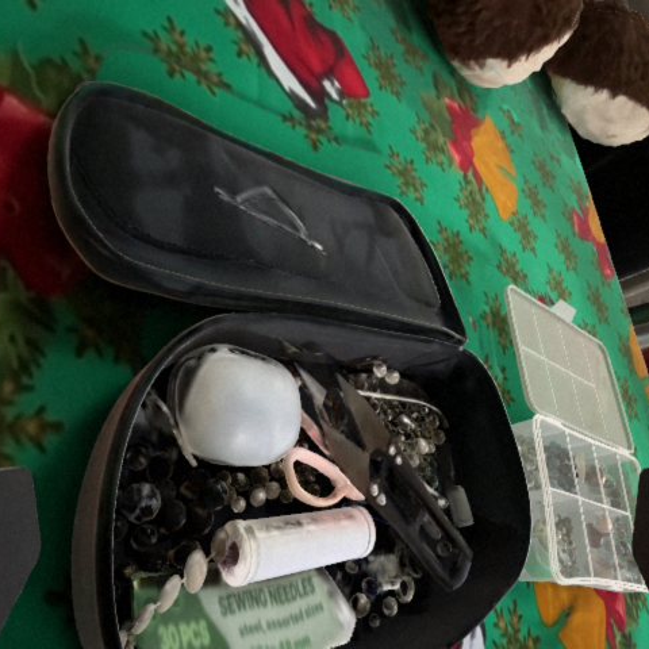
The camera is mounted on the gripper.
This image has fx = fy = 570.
Lateral offset, tool tip to the black thread snips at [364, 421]? Don't use digits.
Six millimetres to the right
What's the sideways correction so the jaws line up with the white thread spool? Don't use digits.
Five millimetres to the left
Side of the white rounded block at [221, 406] with respect to the end effector: left or right?
Left
If the end effector travels 200 millimetres straight along where it's pointed, does it stop short of the white rounded block at [221, 406]? Return a boolean.
False
How much does the wrist need to advance for the fingertips to be even with the pink-handled small scissors at [340, 492]? Don't use digits.
One hundred seventeen millimetres
Along the approach vector, what's the offset from the TCP to the black thread snips? Don't use digits.
One hundred thirty-eight millimetres
In the camera on the hand, the white thread spool is how much up or down from the gripper center line? Don't use digits.
Seventy-one millimetres down
How much lateral travel brings the tool tip in line with the spot at [61, 338]? Don't use digits.
Ninety-three millimetres to the left
